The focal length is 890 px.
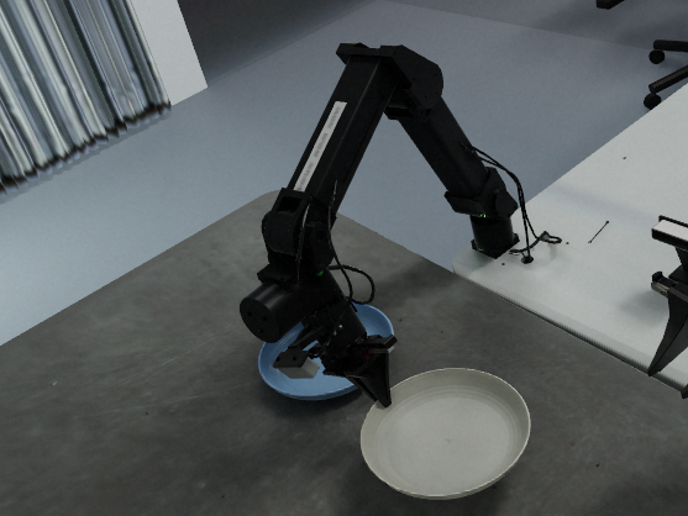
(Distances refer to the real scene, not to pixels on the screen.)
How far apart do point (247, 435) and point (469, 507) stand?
329 millimetres

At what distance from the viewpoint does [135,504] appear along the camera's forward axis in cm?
113.2

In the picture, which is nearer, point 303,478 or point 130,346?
point 303,478

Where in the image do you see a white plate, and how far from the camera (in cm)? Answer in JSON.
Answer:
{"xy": [446, 421], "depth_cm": 106.0}

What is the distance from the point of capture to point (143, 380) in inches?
52.42

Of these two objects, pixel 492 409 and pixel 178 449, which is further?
pixel 178 449

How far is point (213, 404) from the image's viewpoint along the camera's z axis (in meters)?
1.25

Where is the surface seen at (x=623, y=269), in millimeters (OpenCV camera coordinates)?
(399, 17, 1264)

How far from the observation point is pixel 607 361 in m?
1.14

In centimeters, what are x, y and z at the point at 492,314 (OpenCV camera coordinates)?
(21.2, 8.0, 126.4)

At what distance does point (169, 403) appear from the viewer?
127.6 cm

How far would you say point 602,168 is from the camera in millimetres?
1481

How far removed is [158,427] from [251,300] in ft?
1.14

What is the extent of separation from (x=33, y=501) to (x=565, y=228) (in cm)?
86.0

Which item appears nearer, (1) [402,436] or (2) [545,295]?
(1) [402,436]

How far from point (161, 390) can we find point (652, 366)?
2.412 feet

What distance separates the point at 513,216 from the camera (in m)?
1.44

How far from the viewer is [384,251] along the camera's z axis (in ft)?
4.78
